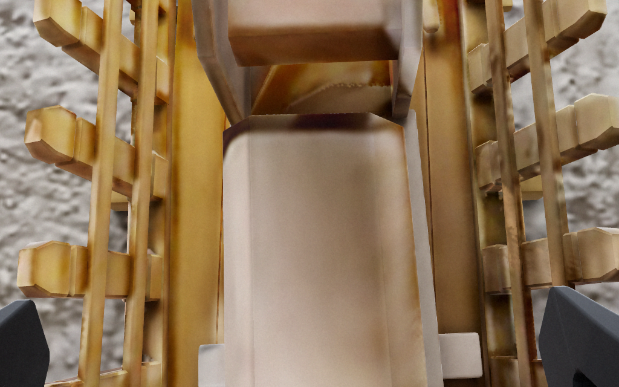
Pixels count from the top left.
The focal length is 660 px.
(1) Quick check: point (453, 99) or point (233, 349), which is closer to the claw? Reply in plain English.
Solution: The answer is point (233, 349).
(2) Teleop check — nudging the hand 13 inches forward, would it still be short of point (473, 137)?
Solution: no
(3) left or right to line up w/ point (473, 137)? Reply in plain English.
Solution: Right, that's it.
